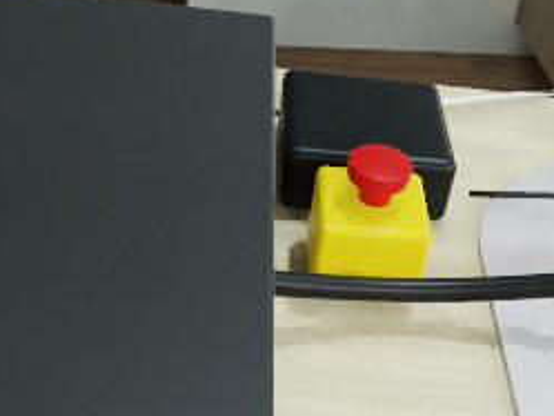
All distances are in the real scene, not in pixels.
A straight line from the spot at pixel (210,152) to the spot at pixel (352,385) would be 6.3 inches long.
A straight line from the spot at pixel (52,314) to the spot at pixel (332,203) would be 8.1 inches long.
A straight line from the spot at pixel (190,92) to the spot at pixel (432,352) would be 8.8 inches long.
Of the spot at pixel (332,203) and the spot at pixel (130,414), nearest the camera position is the spot at pixel (130,414).
For the spot at pixel (52,314) versus the spot at pixel (190,92), closer to the camera is the spot at pixel (52,314).
The estimated depth of the spot at pixel (210,152) from the camera is 24.2 inches.
The spot at pixel (432,352) lies at roughly 24.7 inches from the camera.
The distance from the camera to the spot at pixel (352,385) comes out to 23.6 inches.
